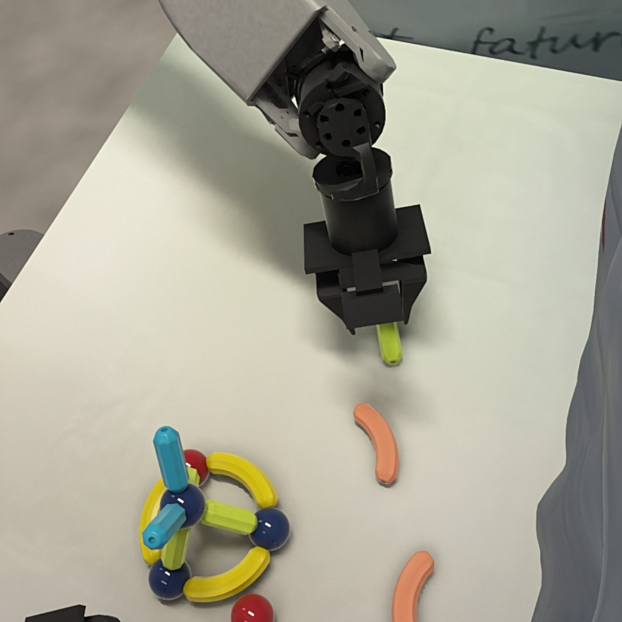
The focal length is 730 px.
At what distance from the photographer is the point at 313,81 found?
0.509m

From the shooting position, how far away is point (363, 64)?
0.502 meters

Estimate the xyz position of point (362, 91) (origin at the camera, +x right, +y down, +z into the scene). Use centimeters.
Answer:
(3.5, -15.0, 49.8)

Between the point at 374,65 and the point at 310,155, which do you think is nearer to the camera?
the point at 374,65

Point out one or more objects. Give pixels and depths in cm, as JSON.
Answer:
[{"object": "lime green cylinder", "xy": [391, 338], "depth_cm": 67.2}, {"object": "orange curved cylinder", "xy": [383, 437], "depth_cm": 62.9}]

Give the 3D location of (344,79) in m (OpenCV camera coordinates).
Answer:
(0.022, -0.155, 0.489)

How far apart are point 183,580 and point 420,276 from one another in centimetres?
31.5

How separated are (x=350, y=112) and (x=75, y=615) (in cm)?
39.2

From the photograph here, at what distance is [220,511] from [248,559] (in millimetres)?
54

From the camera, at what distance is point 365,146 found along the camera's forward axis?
1.685 ft

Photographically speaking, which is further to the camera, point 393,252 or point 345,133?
point 393,252

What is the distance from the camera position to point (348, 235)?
576mm

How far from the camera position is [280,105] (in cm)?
56.5

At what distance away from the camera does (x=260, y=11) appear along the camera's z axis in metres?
0.499

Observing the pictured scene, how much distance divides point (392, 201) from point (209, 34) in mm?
185

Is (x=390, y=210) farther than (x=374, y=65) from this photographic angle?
Yes

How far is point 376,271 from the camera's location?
54.5cm

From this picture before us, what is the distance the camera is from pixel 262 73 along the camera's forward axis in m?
0.516
